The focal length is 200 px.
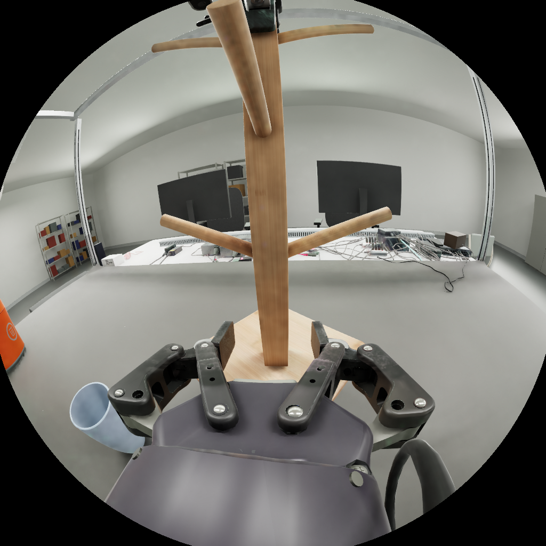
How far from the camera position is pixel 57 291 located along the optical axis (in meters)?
0.873

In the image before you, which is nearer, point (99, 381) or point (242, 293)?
point (99, 381)

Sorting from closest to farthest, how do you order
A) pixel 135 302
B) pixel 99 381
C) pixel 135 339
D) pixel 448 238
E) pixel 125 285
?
pixel 99 381 → pixel 135 339 → pixel 135 302 → pixel 125 285 → pixel 448 238

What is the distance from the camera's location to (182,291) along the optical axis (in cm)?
61.3

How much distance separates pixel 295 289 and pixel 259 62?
21.32 inches

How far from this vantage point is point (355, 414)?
0.218 m

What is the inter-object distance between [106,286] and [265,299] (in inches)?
38.32

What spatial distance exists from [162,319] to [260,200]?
0.493 metres

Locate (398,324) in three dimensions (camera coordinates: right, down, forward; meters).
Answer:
(0.290, 0.119, 0.381)

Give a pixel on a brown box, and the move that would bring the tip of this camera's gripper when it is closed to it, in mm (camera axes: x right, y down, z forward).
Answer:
(450, 238), offset (940, -231, 572)

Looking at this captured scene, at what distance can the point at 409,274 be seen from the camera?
594 mm

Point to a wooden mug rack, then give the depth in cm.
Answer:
(279,337), 16.7 cm

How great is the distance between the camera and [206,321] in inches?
18.08

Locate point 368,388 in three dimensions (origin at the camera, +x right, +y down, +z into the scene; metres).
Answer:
(0.054, 0.066, 0.089)

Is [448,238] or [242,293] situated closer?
[242,293]

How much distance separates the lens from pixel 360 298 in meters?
0.500

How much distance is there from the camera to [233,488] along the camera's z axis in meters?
0.017

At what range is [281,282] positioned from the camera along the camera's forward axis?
0.465ft

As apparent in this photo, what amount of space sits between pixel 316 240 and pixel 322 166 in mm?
1187
